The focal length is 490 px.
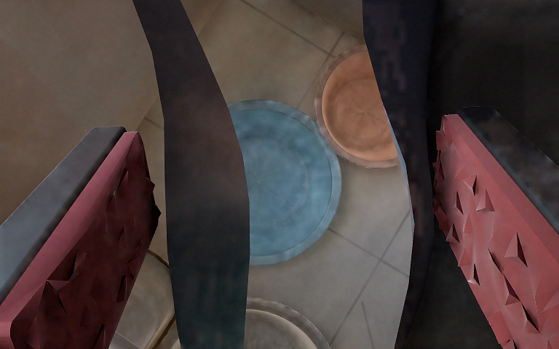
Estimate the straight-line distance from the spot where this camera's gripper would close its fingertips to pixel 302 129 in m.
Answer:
0.837

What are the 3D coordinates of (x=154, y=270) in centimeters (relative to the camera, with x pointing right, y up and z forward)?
(-23.5, -18.0, 91.8)

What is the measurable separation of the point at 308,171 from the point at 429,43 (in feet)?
2.847

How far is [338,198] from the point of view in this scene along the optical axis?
891 millimetres

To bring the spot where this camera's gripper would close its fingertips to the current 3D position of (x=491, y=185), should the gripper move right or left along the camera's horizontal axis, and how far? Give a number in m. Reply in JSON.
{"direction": "right", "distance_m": 0.022}

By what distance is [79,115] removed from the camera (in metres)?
0.681

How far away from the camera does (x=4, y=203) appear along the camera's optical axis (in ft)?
2.068

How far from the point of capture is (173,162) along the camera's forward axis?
74 mm

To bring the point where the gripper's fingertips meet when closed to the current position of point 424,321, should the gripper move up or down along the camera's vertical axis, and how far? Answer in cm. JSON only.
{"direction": "down", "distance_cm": 3.4}

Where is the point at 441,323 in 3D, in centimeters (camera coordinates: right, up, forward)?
(3.7, -3.4, 11.1)

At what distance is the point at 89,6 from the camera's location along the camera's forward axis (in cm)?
53.5

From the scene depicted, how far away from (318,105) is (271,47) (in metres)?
0.183

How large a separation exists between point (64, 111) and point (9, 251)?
64.3 centimetres

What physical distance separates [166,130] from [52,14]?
48.2 centimetres

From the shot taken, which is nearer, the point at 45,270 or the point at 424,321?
the point at 45,270

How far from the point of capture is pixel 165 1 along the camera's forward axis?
0.089 m

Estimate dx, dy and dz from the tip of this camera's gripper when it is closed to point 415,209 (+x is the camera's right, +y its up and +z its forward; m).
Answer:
(0.022, -0.007, 0.008)

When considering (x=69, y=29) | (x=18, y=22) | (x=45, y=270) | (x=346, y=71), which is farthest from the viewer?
(x=346, y=71)

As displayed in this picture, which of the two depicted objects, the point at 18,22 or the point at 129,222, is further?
the point at 18,22

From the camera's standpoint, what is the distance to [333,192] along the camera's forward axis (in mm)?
890

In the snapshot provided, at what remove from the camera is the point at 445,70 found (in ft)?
0.360

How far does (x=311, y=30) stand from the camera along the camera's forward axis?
0.982 metres

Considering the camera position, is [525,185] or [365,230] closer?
[525,185]

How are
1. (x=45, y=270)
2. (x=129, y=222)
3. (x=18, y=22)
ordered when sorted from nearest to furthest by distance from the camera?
1. (x=45, y=270)
2. (x=129, y=222)
3. (x=18, y=22)

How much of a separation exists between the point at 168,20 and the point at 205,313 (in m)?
0.050

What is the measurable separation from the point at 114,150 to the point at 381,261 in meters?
0.970

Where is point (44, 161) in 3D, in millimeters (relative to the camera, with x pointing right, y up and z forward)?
(-321, 17, 665)
